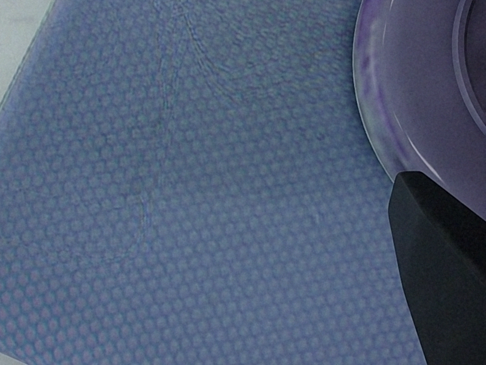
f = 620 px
Operator: Give me the range from the camera to pixel (125, 72). Tell me briefly.
Robot: Roughly 27 cm.
Operator: hand lined up w/ pixel (217, 7) to within 3 cm? (yes/no)
Robot: no
Operator: Left or right of the claw is pixel (6, 169)? Tell me briefly.
Robot: Left.
Operator: Is pixel (125, 72) located on the left relative to the gripper in this image? (yes/no)
Robot: yes
Operator: From this vantage point, how far off is pixel (217, 7)? Tell me briefly.
Robot: 27 cm.
